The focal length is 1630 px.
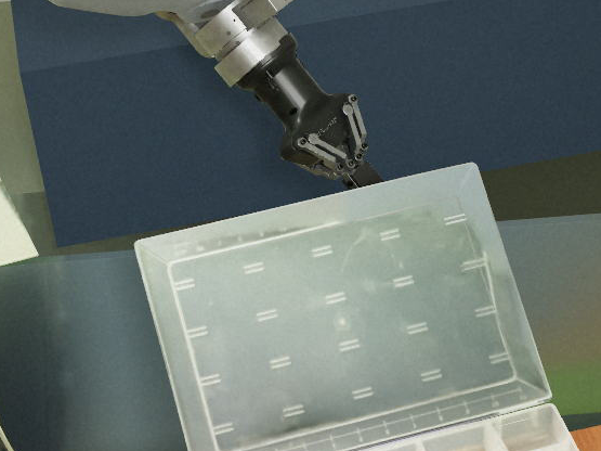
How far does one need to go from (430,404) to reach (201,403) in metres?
0.205

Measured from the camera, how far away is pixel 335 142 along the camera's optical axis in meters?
1.528

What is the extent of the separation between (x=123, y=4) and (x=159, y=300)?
0.877ft

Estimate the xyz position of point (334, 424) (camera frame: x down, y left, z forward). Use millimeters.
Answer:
(177, -30, 1456)

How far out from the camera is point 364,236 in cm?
151.3

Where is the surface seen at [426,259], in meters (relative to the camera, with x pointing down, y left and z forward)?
(0.032, -0.116, 1.512)

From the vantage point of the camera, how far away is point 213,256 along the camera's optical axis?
4.902ft

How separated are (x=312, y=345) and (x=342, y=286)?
6.2 centimetres

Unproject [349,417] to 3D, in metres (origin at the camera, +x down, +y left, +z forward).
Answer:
(0.172, -0.044, 1.459)

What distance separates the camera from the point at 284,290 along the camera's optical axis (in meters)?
1.490

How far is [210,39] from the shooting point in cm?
150.6

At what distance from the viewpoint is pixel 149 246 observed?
1485mm

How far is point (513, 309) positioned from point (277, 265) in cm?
22.0

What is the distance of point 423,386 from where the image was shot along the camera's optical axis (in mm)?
1474

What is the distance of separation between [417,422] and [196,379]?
20.1 centimetres

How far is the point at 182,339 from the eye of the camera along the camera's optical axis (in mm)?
1465

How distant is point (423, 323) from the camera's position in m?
1.491

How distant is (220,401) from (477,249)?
27.9 cm
